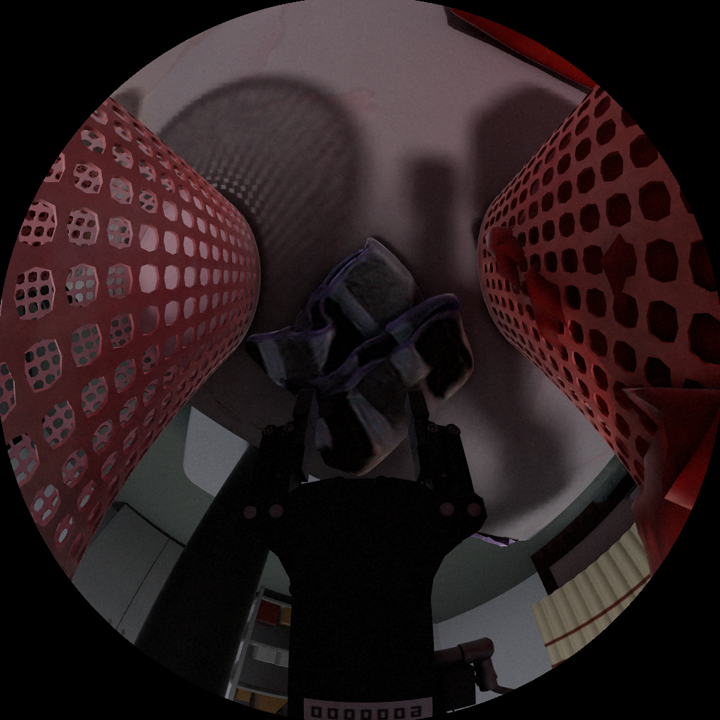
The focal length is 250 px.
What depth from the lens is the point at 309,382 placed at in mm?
206

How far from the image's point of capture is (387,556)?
6.2 centimetres

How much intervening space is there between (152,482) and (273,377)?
59.50 inches

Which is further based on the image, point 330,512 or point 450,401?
point 450,401

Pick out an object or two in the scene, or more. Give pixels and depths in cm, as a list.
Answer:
- pink basket (185, 294): 9.2 cm
- towel (398, 348): 18.4 cm

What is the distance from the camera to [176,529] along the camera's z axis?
1114 mm

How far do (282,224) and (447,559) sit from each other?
166.1 centimetres

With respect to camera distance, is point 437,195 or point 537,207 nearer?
point 537,207

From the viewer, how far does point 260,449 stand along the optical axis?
0.325 ft

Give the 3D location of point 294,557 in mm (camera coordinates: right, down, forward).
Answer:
(-21, 64, 62)

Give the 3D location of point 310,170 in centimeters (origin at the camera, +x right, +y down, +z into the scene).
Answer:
(-4.6, -17.7, 18.4)

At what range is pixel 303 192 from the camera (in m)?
0.192

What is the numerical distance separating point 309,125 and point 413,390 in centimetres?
26.3

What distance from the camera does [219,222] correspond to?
122mm

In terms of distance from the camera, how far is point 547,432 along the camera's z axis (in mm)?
261

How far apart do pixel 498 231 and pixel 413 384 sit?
0.420 ft

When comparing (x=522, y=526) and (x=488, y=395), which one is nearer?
(x=488, y=395)

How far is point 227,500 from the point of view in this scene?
331mm
